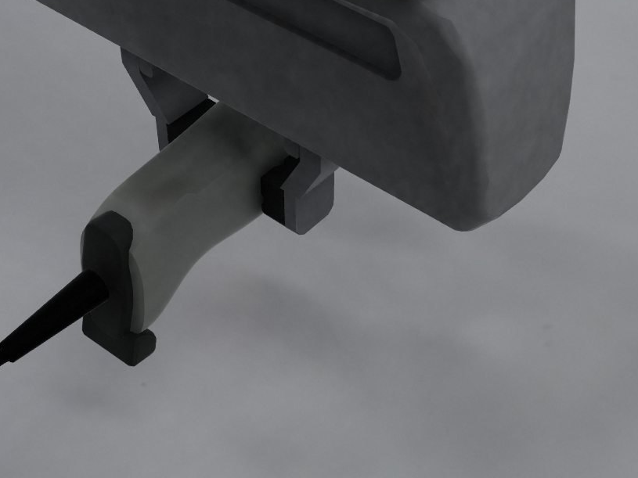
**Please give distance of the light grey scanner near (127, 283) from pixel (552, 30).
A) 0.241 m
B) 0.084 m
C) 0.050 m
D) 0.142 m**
D

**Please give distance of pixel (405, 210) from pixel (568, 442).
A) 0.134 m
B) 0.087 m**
A

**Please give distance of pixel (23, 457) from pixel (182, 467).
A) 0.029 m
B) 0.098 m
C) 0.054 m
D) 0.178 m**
C

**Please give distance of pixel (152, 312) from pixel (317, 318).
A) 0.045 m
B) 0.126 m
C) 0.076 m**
B

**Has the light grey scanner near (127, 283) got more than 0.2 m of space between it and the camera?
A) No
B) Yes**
B

